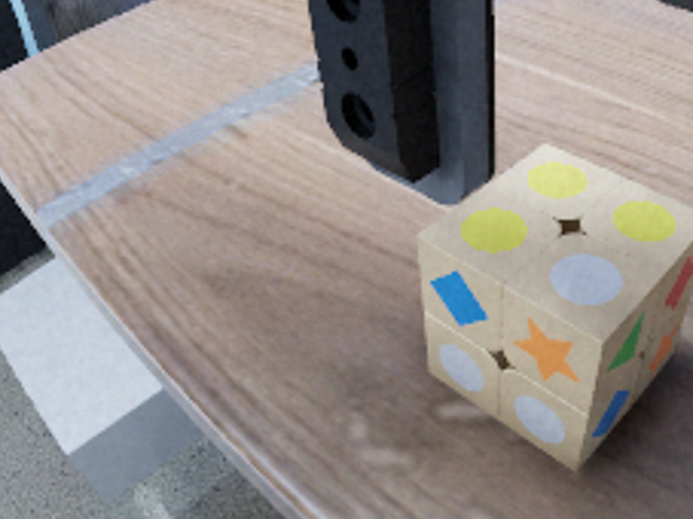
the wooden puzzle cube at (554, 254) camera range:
13.8 centimeters
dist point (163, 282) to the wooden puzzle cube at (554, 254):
13.8 centimeters
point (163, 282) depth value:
22.5 centimeters
